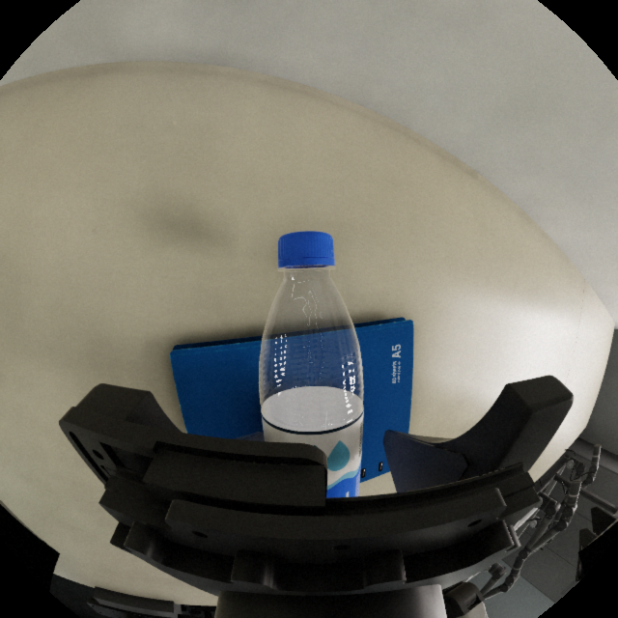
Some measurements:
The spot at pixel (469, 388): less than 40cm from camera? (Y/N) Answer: Y
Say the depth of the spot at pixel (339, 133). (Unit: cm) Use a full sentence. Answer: Looking through the camera, the spot at pixel (339, 133) is about 18.1cm away.
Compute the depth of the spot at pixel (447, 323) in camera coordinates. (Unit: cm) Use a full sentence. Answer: The depth of the spot at pixel (447, 323) is 24.3cm.
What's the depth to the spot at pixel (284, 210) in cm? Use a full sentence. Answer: The distance from the camera to the spot at pixel (284, 210) is 17.8cm.
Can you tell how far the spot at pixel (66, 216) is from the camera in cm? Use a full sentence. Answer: The spot at pixel (66, 216) has a depth from the camera of 12.6cm.
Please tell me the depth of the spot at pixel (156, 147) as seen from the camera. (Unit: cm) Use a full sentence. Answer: The camera is separated from the spot at pixel (156, 147) by 14.1cm.
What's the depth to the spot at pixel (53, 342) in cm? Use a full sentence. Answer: Looking through the camera, the spot at pixel (53, 342) is about 13.3cm away.
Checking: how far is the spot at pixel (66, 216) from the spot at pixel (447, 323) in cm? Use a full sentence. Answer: The estimated distance from the spot at pixel (447, 323) to the spot at pixel (66, 216) is 34.7cm.
